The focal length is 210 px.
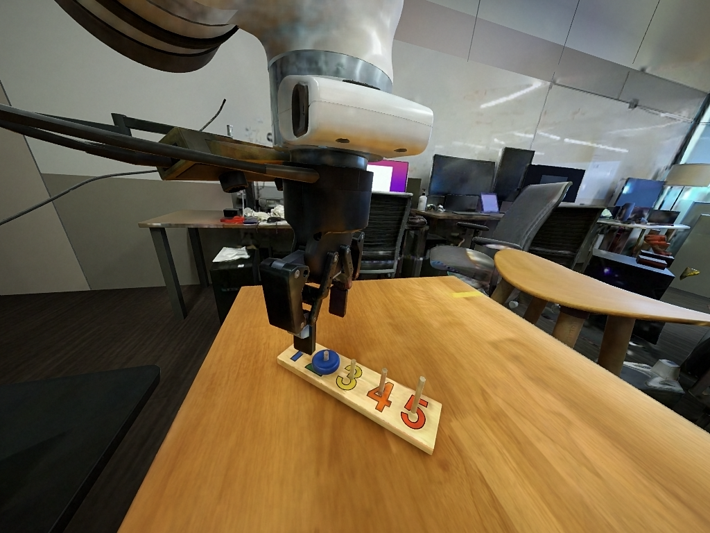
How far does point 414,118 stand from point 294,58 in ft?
0.265

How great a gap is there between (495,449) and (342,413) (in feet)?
0.540

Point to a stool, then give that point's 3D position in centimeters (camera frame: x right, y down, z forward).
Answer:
(560,285), at (56.3, 5.2, 58.5)

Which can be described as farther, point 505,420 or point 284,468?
point 505,420

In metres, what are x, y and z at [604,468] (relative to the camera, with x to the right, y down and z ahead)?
(0.249, 0.202, 0.213)

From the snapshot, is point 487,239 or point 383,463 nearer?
point 383,463

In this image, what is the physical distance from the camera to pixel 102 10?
0.369 ft

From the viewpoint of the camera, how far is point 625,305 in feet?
1.515

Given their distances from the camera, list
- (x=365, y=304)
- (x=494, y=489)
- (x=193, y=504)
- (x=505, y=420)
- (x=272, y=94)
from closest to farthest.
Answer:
1. (x=272, y=94)
2. (x=193, y=504)
3. (x=494, y=489)
4. (x=505, y=420)
5. (x=365, y=304)

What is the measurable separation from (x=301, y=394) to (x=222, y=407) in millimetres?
88

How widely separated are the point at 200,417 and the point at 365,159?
0.312 meters

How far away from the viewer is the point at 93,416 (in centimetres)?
22.5

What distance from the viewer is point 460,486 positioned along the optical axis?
0.193 metres

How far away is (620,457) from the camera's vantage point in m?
0.223

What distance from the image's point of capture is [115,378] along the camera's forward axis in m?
0.267

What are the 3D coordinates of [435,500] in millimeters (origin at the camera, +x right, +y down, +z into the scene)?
(69, 201, 183)

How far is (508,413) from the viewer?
0.851ft

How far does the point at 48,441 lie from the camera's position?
20.3 centimetres
